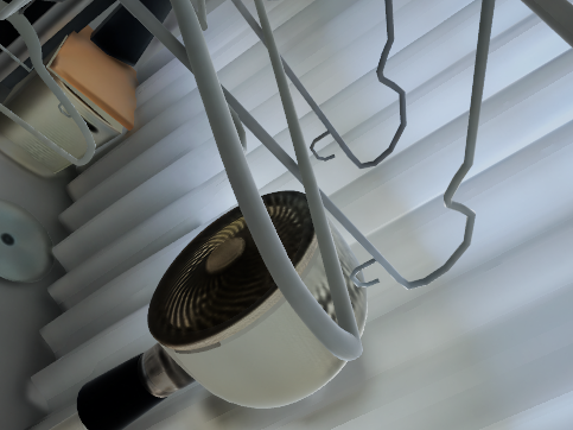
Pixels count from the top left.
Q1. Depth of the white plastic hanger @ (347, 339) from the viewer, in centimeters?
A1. 18.0 centimeters

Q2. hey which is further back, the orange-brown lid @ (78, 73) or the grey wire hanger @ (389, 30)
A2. The orange-brown lid

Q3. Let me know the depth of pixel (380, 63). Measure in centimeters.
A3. 41.9 centimeters

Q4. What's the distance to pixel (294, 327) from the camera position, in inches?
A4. 22.1 inches

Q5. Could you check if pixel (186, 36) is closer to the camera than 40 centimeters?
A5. Yes

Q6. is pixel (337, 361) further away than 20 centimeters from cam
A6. Yes

